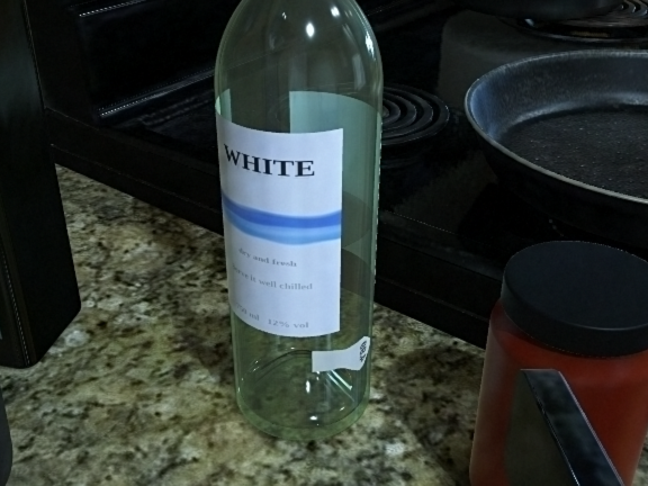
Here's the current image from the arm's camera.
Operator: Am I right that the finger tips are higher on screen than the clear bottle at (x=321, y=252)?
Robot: no
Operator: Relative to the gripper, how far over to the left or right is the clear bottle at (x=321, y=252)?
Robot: 2.4 cm to the right
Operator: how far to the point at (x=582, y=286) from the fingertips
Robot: 21.3 cm
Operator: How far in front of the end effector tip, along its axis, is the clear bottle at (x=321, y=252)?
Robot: 19.5 cm
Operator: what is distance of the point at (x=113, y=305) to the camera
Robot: 52.8 cm
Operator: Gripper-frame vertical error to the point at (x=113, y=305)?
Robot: 18.4 cm down
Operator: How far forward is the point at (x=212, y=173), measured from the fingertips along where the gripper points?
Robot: 43.0 cm
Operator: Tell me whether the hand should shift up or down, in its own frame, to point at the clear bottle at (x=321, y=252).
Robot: down
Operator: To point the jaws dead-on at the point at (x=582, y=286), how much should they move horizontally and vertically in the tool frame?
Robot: 12.7 cm to the right / 7.0 cm down
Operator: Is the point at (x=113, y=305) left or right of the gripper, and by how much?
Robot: 10.6 cm to the left
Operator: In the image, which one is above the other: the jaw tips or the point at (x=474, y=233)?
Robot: the point at (x=474, y=233)
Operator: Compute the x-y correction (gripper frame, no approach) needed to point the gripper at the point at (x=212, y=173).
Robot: 4.4 cm to the left / 12.4 cm down
